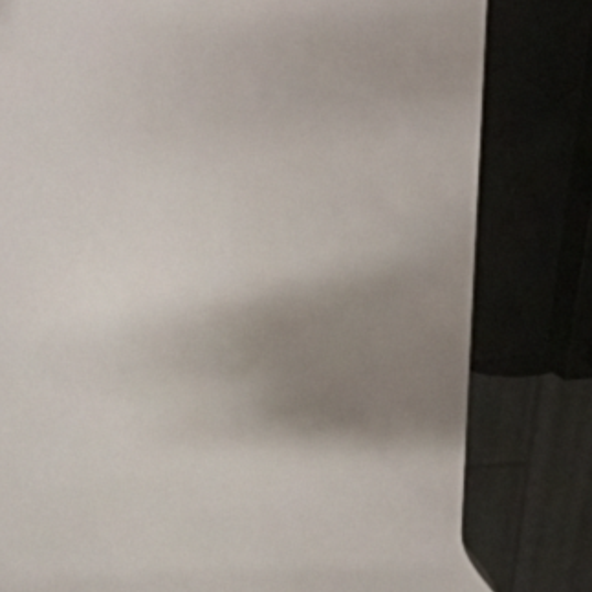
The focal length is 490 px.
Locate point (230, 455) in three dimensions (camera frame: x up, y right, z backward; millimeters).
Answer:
(-65, -27, -189)

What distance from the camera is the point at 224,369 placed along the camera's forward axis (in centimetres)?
18.3

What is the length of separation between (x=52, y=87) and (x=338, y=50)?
0.086 m

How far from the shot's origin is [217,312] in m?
0.180

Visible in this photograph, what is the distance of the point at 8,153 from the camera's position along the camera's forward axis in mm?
168

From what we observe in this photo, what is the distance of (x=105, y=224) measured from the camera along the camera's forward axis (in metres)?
0.174

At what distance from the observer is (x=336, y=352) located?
0.605 feet

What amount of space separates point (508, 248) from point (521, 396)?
36.6cm

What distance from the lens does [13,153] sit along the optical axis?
16.9 cm

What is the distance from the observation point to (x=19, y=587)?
19.5cm

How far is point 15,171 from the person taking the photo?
0.555 feet

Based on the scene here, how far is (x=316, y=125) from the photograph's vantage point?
0.174 metres

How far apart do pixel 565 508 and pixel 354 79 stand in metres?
1.107

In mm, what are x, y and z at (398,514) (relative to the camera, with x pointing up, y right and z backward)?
(-89, 40, -196)

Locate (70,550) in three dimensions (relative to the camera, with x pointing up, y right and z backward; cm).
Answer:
(-11.8, -10.5, -19.3)
